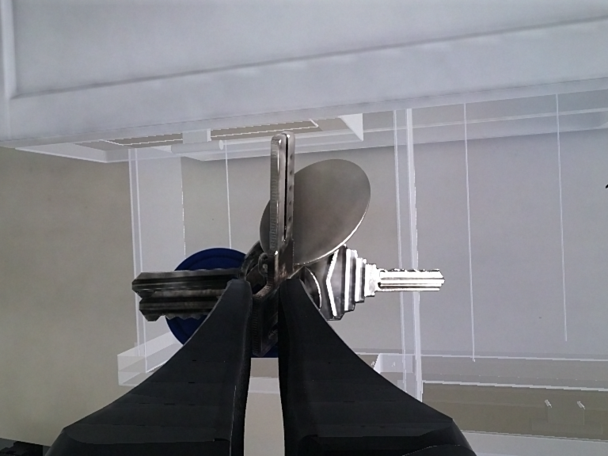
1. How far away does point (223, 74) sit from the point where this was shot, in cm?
19.1
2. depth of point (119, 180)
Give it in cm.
47.5
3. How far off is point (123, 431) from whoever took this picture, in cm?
6.0
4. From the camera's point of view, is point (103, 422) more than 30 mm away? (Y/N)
Y
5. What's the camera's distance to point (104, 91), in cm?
20.5
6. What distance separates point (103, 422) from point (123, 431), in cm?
0.4
